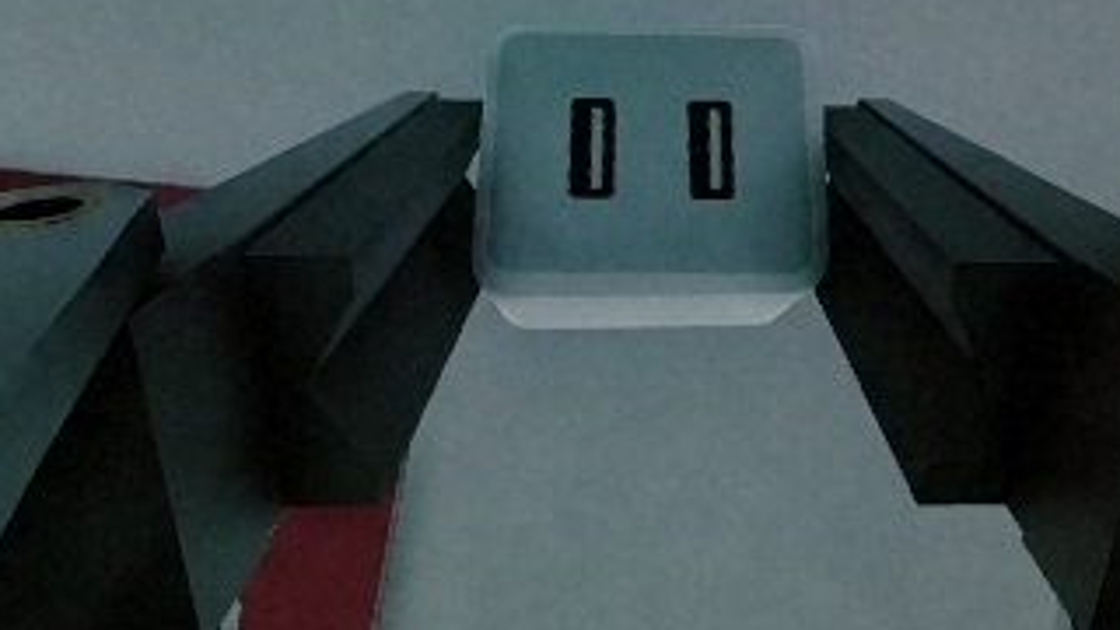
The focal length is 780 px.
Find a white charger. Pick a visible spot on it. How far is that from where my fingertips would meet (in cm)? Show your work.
Where the fingertips would meet: at (648, 173), depth ~ 11.1 cm
White charger: at (649, 176), depth ~ 9.2 cm
Ahead = object depth - fingertip depth = 9.2 - 11.1 = -1.9 cm
Right of the fingertips ~ 0.0 cm
Down from the fingertips ~ 0.1 cm
Total distance = sqrt(ahead**2 + right**2 + down**2) = sqrt((-1.9)**2 + 0.0**2 + 0.1**2) = 1.9 cm
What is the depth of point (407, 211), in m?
0.067
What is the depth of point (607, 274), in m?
0.088
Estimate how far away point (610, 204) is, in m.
0.090
